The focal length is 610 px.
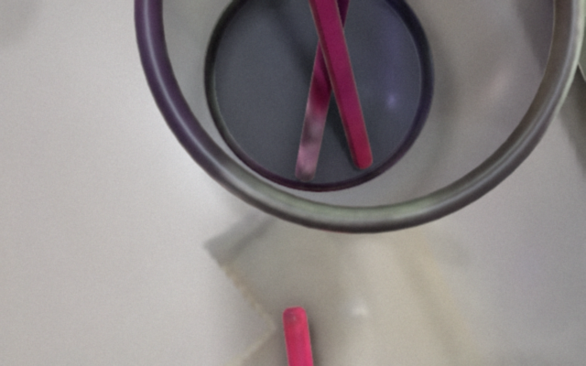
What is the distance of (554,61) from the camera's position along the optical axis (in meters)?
0.126

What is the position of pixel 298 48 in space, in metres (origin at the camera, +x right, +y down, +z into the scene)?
(0.002, -0.048, 0.219)

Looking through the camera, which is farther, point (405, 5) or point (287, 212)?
point (405, 5)

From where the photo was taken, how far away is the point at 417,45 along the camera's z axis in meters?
0.222

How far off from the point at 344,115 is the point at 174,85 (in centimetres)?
7.9

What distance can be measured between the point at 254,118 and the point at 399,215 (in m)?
0.106

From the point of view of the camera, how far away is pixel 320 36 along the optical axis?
163 mm

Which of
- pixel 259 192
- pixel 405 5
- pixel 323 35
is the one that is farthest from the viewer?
pixel 405 5

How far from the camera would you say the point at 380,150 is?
0.727 ft

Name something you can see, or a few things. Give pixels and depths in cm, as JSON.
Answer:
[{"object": "pink pen", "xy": [296, 330], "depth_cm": 21.5}, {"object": "pink pencil", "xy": [328, 8], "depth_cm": 15.4}]

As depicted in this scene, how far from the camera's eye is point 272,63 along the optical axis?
219 millimetres

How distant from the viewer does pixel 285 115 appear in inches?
8.64

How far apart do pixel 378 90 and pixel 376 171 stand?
0.029m

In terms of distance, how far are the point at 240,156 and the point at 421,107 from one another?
0.068 metres

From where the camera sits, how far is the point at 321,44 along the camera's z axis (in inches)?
6.52

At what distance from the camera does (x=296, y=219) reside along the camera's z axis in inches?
4.81

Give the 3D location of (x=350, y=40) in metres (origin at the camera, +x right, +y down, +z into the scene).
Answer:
(0.021, -0.051, 0.220)

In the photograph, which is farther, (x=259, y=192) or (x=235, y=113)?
(x=235, y=113)
